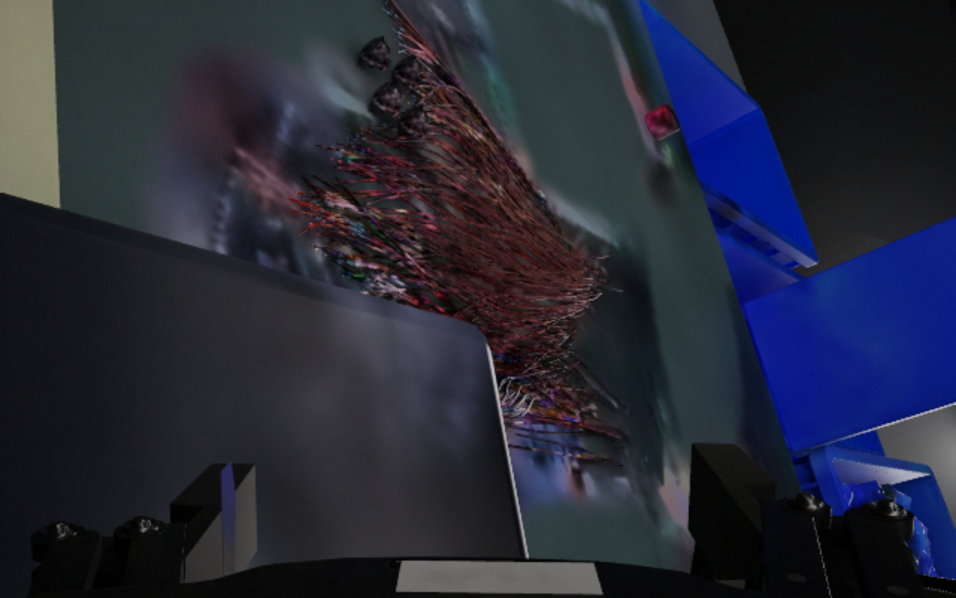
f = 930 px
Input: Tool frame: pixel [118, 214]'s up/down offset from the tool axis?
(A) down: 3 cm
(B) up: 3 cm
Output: B
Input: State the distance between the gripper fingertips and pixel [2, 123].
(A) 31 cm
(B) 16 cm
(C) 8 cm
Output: A
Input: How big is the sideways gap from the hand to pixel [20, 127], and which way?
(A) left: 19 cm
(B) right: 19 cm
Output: A
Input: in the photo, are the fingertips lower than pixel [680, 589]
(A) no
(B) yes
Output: A
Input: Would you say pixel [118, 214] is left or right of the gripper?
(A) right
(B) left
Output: B
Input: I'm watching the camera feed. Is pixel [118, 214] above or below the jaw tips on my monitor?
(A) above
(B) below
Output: A
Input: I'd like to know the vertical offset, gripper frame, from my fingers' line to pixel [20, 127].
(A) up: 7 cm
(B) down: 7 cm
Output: A
